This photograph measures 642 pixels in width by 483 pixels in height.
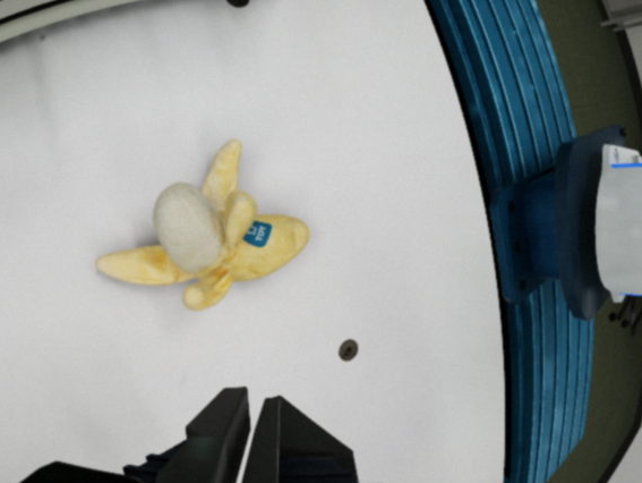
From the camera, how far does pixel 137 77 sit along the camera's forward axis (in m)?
0.226

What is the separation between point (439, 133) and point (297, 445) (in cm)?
34.7

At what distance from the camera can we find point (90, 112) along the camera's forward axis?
212 millimetres

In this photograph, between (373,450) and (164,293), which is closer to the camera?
(164,293)

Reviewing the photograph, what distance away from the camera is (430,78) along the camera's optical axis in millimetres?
349

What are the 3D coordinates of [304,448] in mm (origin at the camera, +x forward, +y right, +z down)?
(62, -3, 37)

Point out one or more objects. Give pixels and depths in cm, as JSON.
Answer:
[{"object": "plush banana", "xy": [230, 251], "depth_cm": 21.6}]

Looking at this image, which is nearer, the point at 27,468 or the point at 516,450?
the point at 27,468

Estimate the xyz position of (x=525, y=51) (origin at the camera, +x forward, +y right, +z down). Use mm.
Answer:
(440, 291, -267)

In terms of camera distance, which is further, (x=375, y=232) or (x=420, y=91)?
(x=420, y=91)

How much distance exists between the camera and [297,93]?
11.12 inches

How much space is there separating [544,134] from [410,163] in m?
0.269

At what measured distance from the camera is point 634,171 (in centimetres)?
29.8

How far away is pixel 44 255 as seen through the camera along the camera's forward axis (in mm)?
202

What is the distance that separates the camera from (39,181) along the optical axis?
0.650 ft

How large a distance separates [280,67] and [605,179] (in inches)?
13.40

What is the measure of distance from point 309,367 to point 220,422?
0.792 feet

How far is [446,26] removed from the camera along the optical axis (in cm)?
41.1
